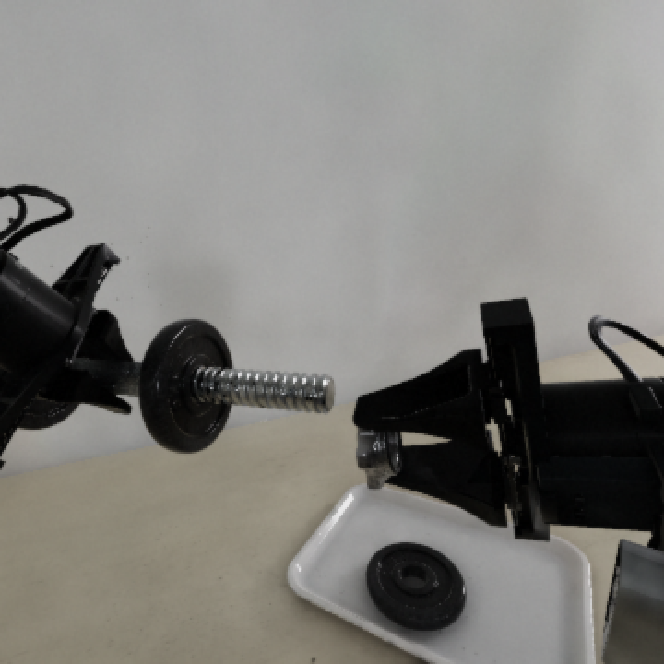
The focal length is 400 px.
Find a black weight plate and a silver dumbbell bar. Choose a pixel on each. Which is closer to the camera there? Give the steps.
Black weight plate: pixel (421, 602), depth ~ 37.2 cm
Silver dumbbell bar: pixel (308, 397), depth ~ 23.7 cm
Comparison: 23.7 < 37.2
Closer to the camera: silver dumbbell bar
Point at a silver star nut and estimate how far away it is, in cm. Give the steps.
Location: (386, 463)
Edges: (379, 431), (379, 488)
Apparent span = 488 - 431 = 57 px
Physical span ~ 3.5 cm
Depth = focal length * physical span / apparent span = 400 * 3.5 / 57 = 24.6 cm
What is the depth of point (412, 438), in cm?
68.9
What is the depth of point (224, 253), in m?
0.726
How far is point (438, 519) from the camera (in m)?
0.489
